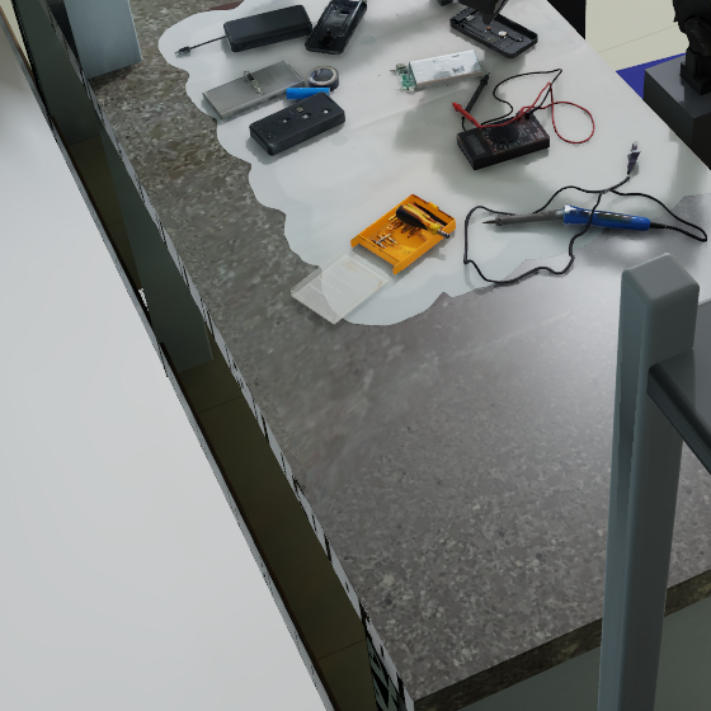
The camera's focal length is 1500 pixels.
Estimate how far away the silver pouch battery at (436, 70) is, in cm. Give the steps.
Actual span: about 13.1 cm
Opposite edges: (398, 78), (479, 63)
Apparent span = sqrt((479 - 398)^2 + (78 - 63)^2) = 82 px
Depth = focal length * actual span / apparent span = 1500 * 13.1 / 82 = 239.6 cm
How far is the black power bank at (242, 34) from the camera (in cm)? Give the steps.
Actual span: about 22.1 cm
Opposite edges: (180, 49), (309, 18)
Apparent span = sqrt((309 - 180)^2 + (49 - 18)^2) = 133 px
Depth = focal length * actual span / apparent span = 1500 * 22.1 / 133 = 249.2 cm
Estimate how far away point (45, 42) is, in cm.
334.7
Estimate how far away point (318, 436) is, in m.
1.917
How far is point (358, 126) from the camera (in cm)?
233.6
